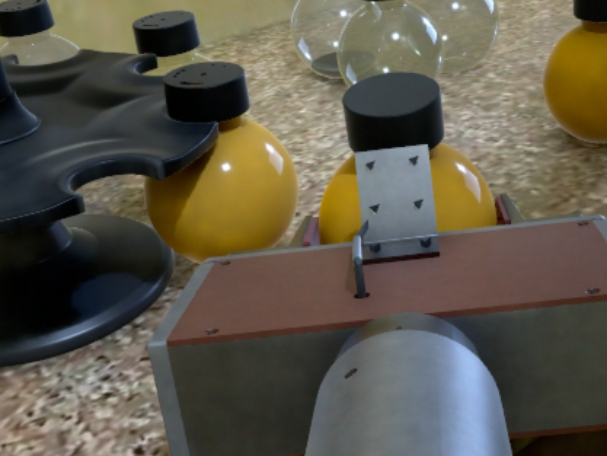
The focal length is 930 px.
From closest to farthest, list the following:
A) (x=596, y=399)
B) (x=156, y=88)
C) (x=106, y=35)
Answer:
(x=596, y=399)
(x=156, y=88)
(x=106, y=35)

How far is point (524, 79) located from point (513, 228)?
420mm

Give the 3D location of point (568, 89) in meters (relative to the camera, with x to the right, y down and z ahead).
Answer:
(0.168, -0.088, 0.582)

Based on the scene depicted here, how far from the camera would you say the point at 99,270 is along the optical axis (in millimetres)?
512

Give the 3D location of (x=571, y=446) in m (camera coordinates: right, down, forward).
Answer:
(0.128, 0.104, 0.433)

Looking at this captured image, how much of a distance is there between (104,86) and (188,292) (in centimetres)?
24.4

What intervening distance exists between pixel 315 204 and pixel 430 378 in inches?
14.59

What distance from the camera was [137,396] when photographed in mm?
439

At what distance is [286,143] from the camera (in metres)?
0.680

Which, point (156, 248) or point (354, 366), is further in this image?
point (156, 248)

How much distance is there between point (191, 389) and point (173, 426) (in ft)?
0.045

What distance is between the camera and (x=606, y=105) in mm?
573

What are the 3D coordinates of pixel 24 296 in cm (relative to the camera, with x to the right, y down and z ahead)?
(-14.4, 3.6, 49.6)

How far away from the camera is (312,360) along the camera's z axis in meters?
0.277

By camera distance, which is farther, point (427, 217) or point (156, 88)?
point (156, 88)

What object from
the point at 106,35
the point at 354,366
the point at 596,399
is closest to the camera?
the point at 354,366

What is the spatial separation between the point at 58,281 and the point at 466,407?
0.335 meters

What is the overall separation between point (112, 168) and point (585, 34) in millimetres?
317

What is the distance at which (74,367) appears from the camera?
1.533ft

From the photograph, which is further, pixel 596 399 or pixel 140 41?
pixel 140 41

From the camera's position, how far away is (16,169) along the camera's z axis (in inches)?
17.33

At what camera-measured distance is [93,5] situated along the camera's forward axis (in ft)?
2.796

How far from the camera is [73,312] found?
0.486 meters
